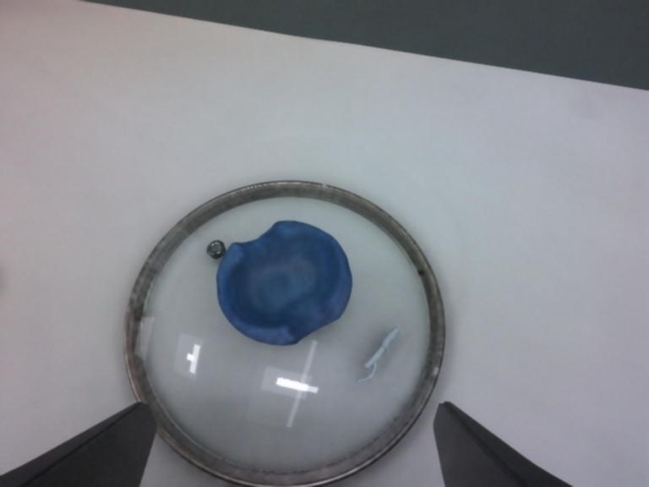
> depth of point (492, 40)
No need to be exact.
~152 centimetres.
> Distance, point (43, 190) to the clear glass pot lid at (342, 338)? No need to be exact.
~21 centimetres.
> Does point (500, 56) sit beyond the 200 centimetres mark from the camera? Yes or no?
No.
